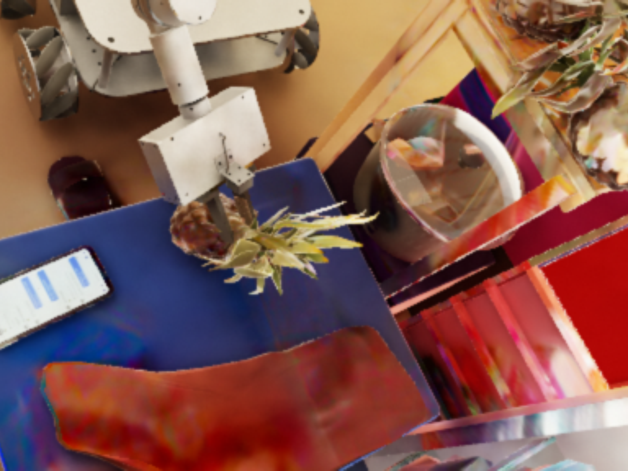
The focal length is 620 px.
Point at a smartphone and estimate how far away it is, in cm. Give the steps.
Location: (79, 278)
Endpoints: (28, 268), (53, 322)
Size in the image = √((53 − 28)² + (322 − 268)²) = 60 px
Physical size ≈ 8.0 cm
Depth = focal length × physical size / size in the image = 620 × 8.0 / 60 = 82.7 cm
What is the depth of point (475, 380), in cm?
93.6
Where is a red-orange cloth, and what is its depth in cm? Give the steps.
Location: (251, 408)
Endpoints: (55, 434), (416, 389)
Size in the image = √((416 − 55)² + (434 − 389)²) = 364 px
Physical size ≈ 49.5 cm
Depth = focal length × physical size / size in the image = 620 × 49.5 / 364 = 84.3 cm
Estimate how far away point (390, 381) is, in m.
0.89
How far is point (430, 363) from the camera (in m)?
1.02
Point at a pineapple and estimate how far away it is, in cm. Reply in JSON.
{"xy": [298, 242], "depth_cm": 72.4}
